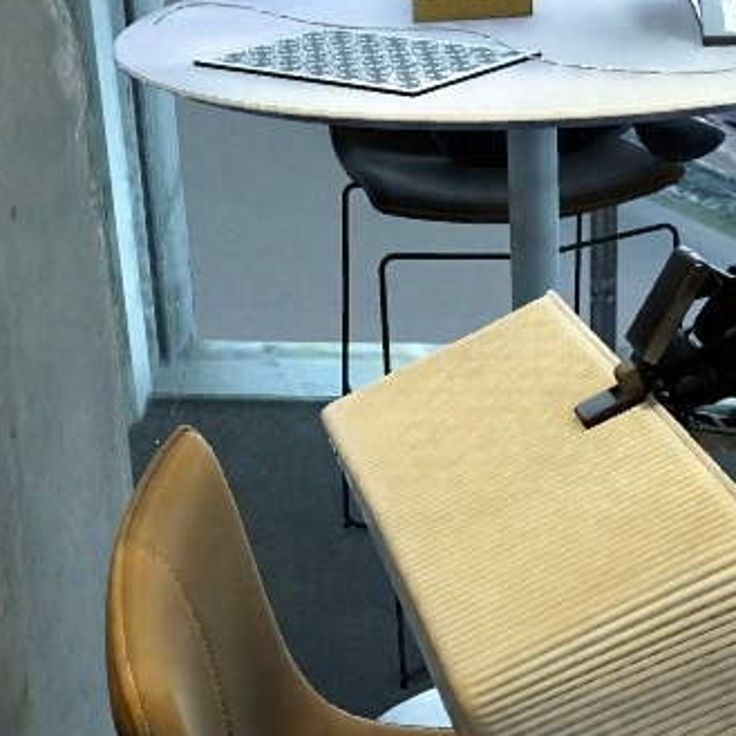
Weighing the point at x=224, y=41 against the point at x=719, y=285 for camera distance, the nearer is the point at x=719, y=285.
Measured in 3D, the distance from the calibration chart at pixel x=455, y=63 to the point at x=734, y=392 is 2.9 ft.
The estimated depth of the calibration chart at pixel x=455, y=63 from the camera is 5.8 ft.
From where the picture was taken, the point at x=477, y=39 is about 6.2 ft away.
